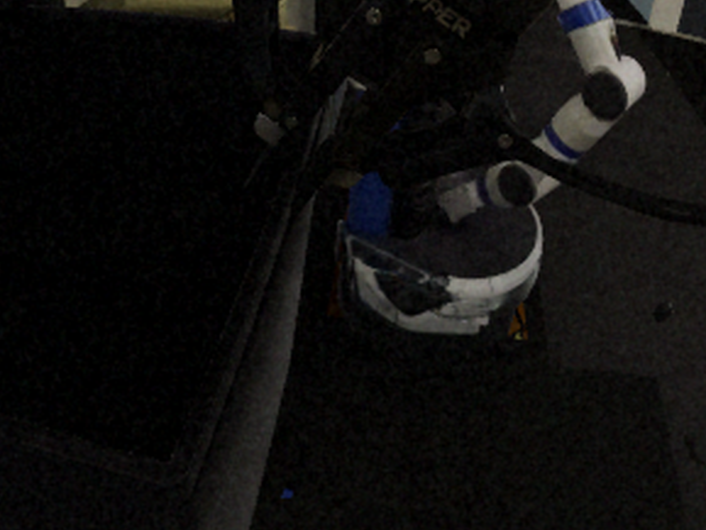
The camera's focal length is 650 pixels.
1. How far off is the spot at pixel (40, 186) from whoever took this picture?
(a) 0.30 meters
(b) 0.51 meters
b
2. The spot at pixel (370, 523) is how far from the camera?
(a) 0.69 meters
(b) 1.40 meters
b
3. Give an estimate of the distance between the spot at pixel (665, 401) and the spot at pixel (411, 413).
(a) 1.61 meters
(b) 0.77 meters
b
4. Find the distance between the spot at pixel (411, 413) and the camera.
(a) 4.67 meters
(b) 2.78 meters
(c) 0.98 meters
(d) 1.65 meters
d
